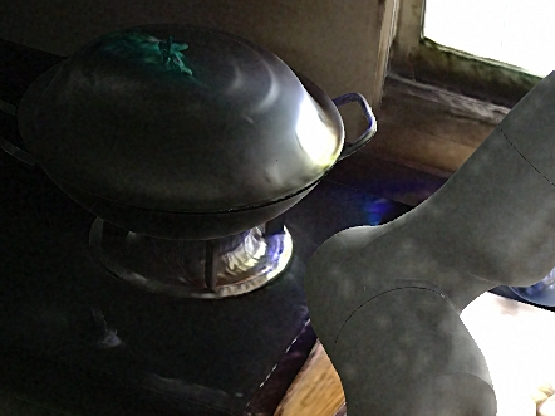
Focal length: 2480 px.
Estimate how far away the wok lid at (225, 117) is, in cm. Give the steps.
Actual span ≈ 35.2 cm
Edge pixels: (17, 117), (341, 117)
Apparent span = 341 - 17 = 324 px
Distance from the camera = focal length · actual span / apparent span = 2480 · 35.2 / 324 = 269.4 cm
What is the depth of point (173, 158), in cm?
257.9
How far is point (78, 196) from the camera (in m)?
2.597
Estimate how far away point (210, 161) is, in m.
2.588
